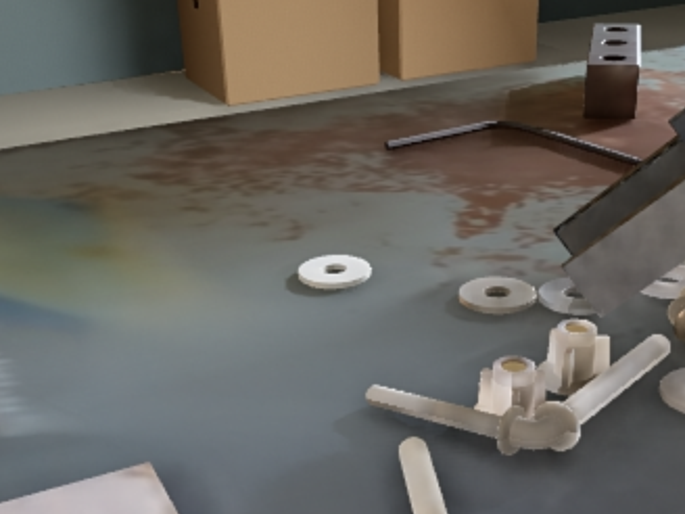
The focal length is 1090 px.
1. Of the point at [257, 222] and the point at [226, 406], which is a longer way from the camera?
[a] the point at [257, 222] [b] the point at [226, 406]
a
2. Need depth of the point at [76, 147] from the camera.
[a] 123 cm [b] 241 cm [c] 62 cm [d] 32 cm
c
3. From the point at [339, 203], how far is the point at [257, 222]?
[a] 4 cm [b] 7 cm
a
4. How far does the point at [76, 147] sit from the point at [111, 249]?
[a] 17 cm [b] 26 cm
a
